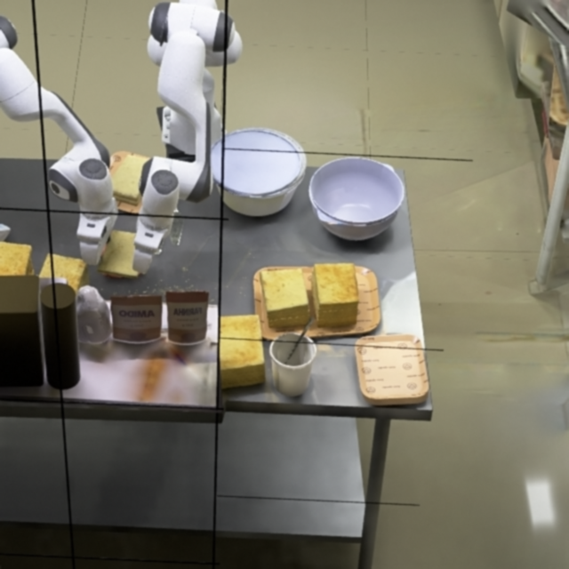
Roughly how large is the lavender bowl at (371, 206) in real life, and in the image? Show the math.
Physical span ≈ 25.7 cm
Edges: (310, 198), (403, 198)
Span in pixels = 403 - 310 = 93 px
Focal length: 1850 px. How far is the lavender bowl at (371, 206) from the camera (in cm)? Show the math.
Depth = focal length · physical span / span in pixels = 1850 · 25.7 / 93 = 511.2 cm
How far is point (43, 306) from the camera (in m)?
4.146
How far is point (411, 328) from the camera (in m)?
4.841
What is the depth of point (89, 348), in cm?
442.5
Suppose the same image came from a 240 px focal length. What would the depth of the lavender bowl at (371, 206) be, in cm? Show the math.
Depth = focal length · physical span / span in pixels = 240 · 25.7 / 93 = 66.3 cm
